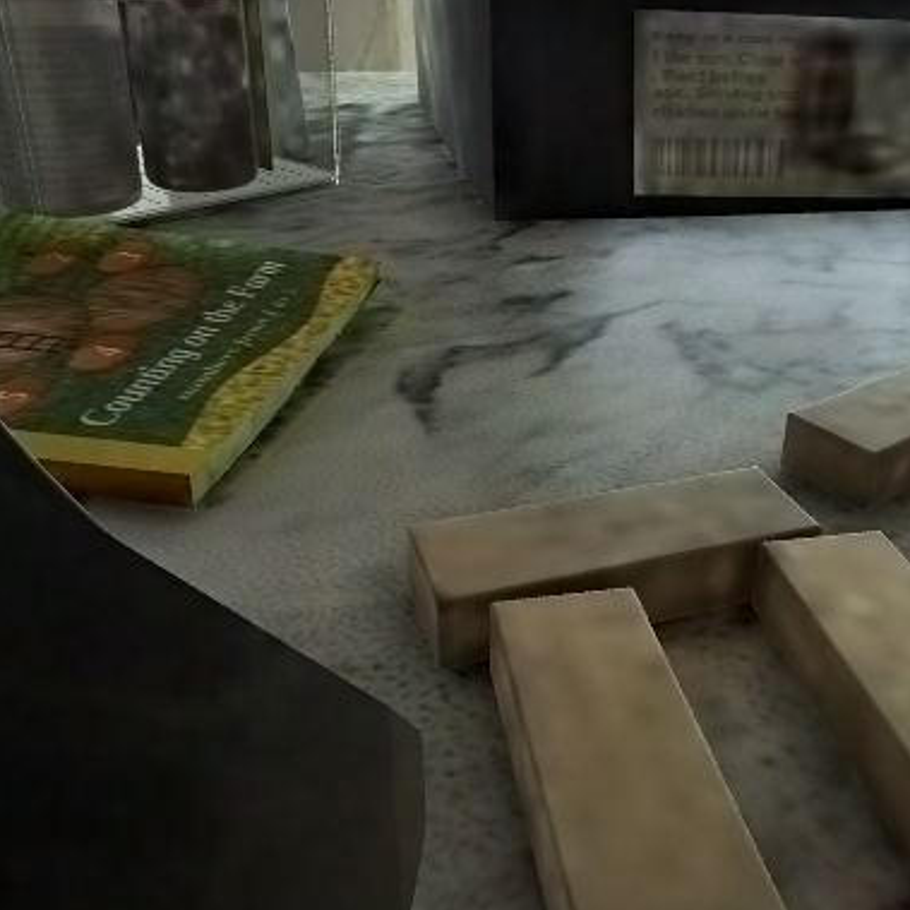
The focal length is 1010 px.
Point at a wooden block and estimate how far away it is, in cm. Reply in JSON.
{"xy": [603, 692], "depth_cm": 14.9}
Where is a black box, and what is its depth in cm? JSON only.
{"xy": [524, 80], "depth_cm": 40.2}
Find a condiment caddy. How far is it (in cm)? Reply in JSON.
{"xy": [58, 92], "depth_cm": 36.2}
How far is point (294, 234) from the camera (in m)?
0.401
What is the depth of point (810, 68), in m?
0.426
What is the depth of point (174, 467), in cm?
21.5
